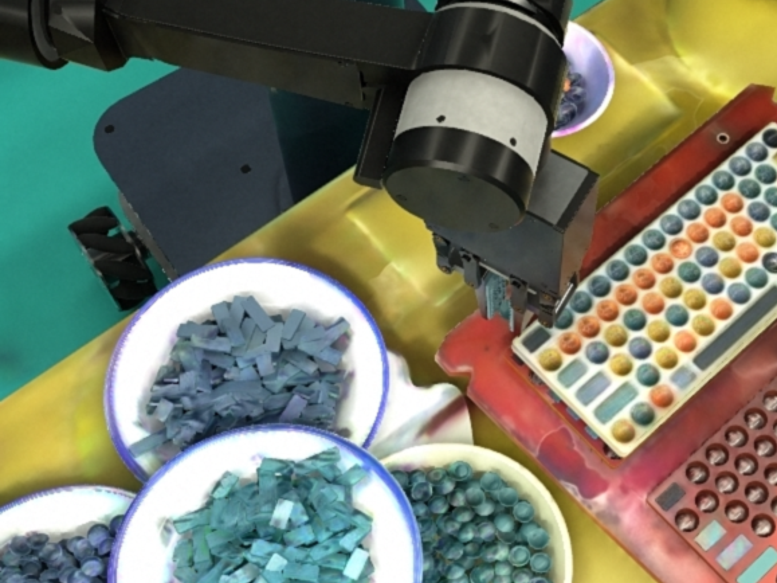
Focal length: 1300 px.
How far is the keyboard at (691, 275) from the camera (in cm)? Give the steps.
Real size ≈ 11.6 cm
Edges: (646, 227), (751, 341)
Size in the image = √((751 − 646)² + (341 − 227)²) = 155 px
Depth = focal length × real size / size in the image = 1300 × 11.6 / 155 = 97.3 cm
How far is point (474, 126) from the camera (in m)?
0.506
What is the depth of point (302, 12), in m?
0.535
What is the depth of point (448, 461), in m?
0.982
